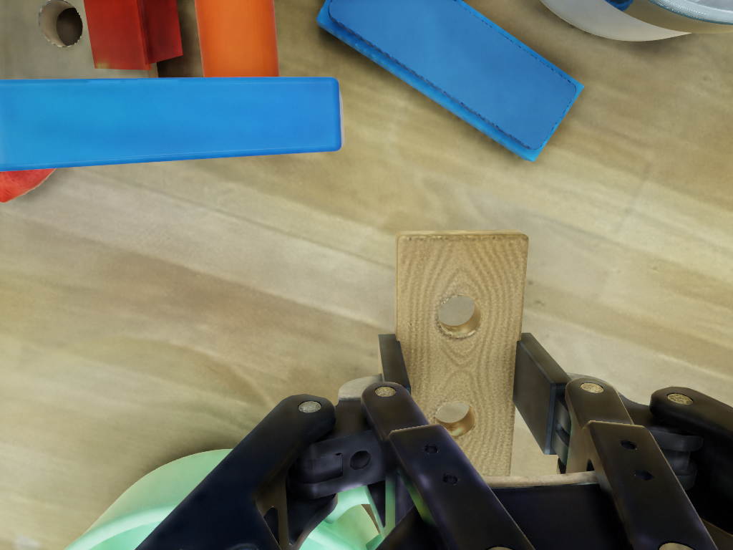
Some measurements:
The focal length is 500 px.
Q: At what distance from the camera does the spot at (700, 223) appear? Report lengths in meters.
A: About 0.210 meters.
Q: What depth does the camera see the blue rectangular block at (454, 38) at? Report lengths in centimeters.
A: About 17.5 centimeters.
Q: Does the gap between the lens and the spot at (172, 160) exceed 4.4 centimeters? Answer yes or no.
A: Yes.
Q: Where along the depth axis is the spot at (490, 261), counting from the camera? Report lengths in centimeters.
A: About 15.3 centimeters.
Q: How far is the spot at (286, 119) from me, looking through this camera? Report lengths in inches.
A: About 4.2 inches.
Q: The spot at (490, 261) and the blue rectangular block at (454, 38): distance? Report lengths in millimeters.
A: About 81 millimeters.
